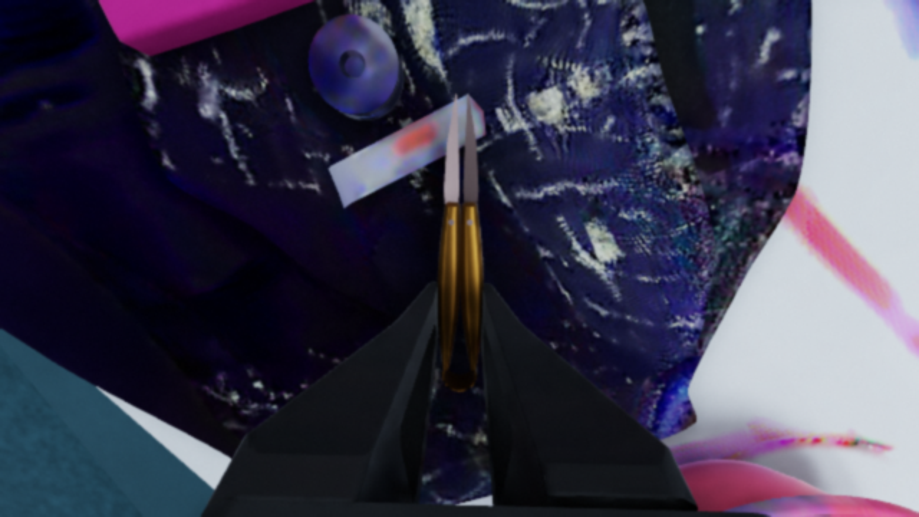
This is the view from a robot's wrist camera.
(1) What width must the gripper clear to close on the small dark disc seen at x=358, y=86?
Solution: 2.7 cm
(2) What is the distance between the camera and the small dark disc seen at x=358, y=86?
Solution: 9.6 cm
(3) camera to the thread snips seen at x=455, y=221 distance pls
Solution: 10.1 cm
